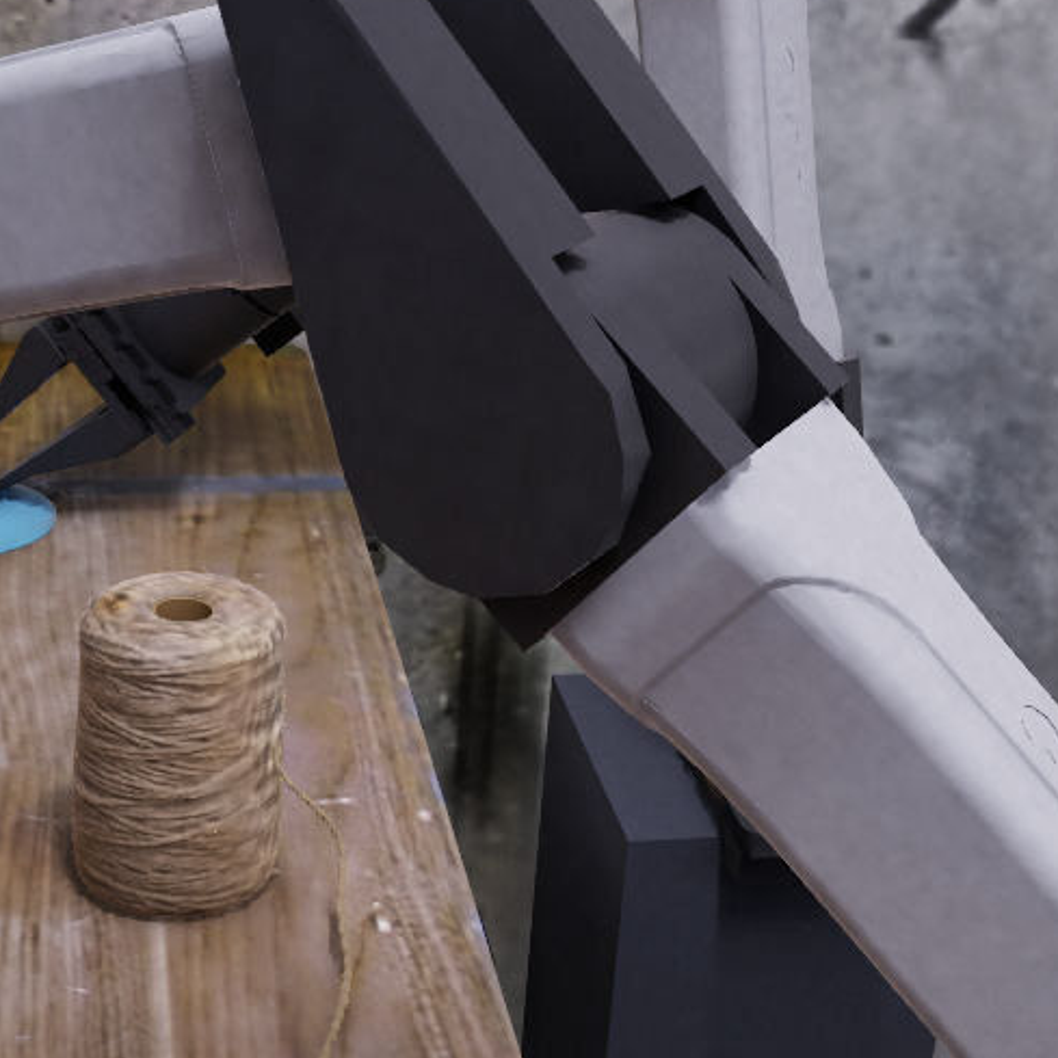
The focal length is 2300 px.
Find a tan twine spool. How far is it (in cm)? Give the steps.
Pixel: (191, 799)
Opposite edges: (174, 917), (182, 571)
Apparent size = √((182 − 174)² + (917 − 571)²) = 346 px
Real size ≈ 11.8 cm
Distance from the camera = focal length × real size ÷ apparent size = 2300 × 11.8 ÷ 346 = 78.4 cm
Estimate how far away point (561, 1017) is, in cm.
98.7
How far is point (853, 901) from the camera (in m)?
0.457
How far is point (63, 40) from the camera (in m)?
1.250
